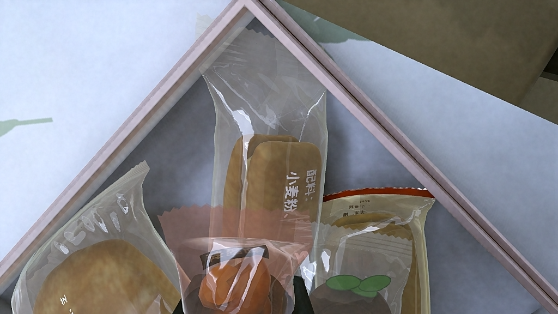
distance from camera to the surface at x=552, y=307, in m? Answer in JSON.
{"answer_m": 0.137}
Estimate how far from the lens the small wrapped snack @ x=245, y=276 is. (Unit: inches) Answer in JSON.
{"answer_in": 3.5}
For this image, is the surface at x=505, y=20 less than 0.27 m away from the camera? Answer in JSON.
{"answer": false}
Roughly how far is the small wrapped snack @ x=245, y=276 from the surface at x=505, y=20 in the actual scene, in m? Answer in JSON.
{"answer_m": 0.473}
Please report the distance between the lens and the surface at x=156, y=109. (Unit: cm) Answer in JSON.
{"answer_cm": 13.3}
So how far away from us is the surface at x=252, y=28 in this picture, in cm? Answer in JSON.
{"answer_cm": 17.7}
